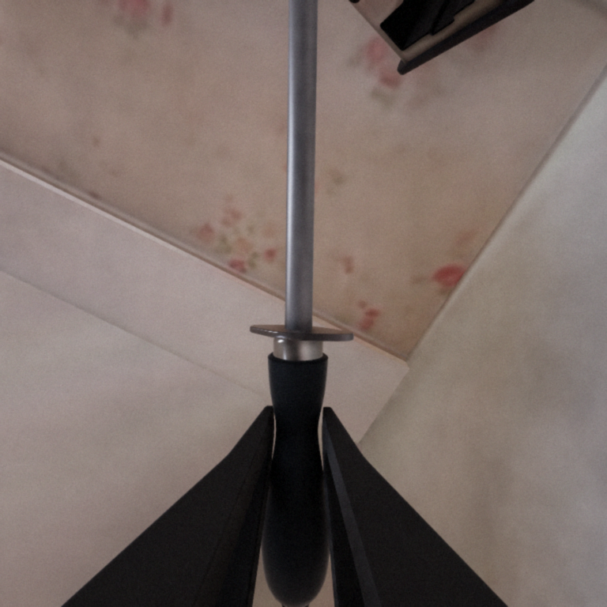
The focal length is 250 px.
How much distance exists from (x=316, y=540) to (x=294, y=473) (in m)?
0.024

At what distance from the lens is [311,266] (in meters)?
0.089

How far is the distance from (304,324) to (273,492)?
0.199ft

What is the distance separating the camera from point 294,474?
0.086 metres

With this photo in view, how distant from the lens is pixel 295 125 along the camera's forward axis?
0.086 metres

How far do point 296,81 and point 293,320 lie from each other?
82mm

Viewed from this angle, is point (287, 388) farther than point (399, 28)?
No

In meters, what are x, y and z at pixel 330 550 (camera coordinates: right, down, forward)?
(0.008, 0.075, 0.075)

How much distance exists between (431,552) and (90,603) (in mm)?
50

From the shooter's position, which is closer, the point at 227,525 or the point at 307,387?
the point at 227,525

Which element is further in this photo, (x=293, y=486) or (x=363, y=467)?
(x=293, y=486)

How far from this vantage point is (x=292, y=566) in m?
0.083

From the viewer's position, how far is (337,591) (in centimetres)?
6.5

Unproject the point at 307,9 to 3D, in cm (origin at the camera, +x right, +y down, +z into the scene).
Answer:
(0.1, -9.9, 8.4)

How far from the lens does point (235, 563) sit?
0.225ft

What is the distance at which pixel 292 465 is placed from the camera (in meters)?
0.086

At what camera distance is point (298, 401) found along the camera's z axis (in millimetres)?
84
